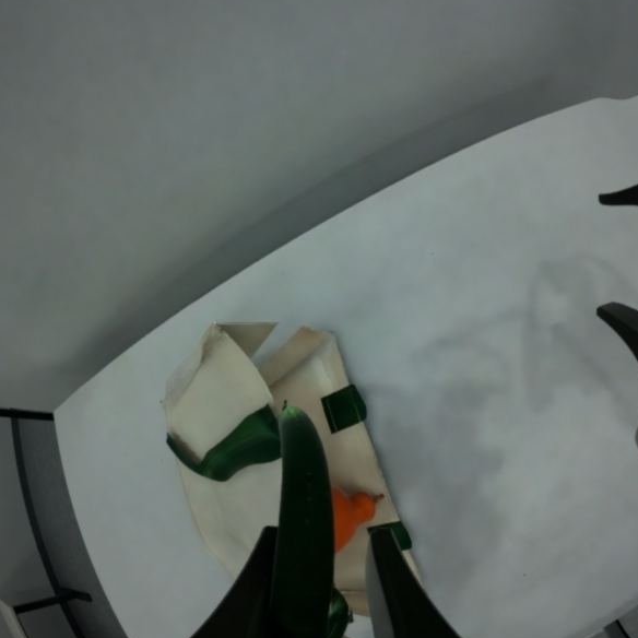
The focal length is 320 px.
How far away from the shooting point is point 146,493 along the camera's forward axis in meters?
0.415

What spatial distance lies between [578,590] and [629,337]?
0.311 metres

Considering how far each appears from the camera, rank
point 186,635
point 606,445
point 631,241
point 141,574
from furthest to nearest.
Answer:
point 141,574, point 186,635, point 631,241, point 606,445

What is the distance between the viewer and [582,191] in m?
0.280

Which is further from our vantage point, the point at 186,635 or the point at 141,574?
the point at 141,574

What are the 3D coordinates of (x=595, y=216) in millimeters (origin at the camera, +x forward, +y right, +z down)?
(269, 324, -121)

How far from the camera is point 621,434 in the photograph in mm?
215

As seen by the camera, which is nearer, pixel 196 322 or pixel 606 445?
pixel 606 445

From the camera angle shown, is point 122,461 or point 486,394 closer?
point 486,394

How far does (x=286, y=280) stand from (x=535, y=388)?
0.310m

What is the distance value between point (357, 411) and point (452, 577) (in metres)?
0.219

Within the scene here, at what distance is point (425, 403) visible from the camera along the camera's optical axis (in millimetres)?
306

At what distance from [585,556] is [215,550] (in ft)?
1.387

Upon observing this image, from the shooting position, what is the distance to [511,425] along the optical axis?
26.8 centimetres

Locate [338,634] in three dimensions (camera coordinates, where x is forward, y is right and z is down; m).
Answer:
(0.123, 0.009, 0.180)

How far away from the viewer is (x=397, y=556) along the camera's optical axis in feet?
0.219

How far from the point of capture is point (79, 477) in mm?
495

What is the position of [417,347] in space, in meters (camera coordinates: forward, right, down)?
(0.322, 0.102, 0.030)

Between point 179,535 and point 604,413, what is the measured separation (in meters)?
0.566

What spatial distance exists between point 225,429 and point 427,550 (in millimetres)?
242

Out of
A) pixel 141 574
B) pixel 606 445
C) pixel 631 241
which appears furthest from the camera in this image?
pixel 141 574

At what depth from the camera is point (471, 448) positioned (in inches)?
10.95

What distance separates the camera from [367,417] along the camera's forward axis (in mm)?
325
